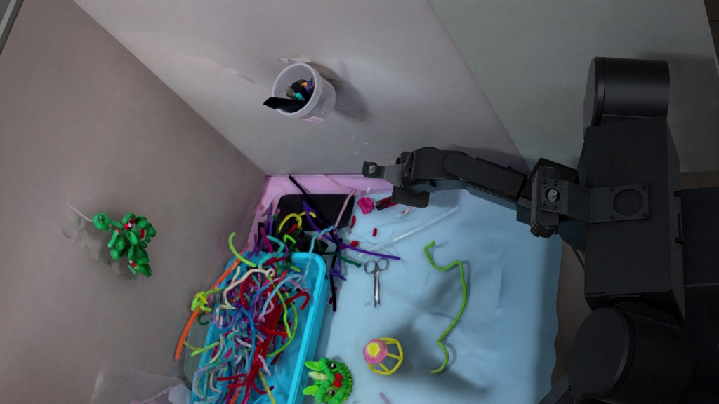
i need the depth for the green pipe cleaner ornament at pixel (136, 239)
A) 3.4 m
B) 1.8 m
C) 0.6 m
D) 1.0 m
B
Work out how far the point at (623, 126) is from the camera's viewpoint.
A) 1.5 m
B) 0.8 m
A
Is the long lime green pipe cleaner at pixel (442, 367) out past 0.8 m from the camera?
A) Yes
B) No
A
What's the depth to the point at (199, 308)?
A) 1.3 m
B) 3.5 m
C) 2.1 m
C
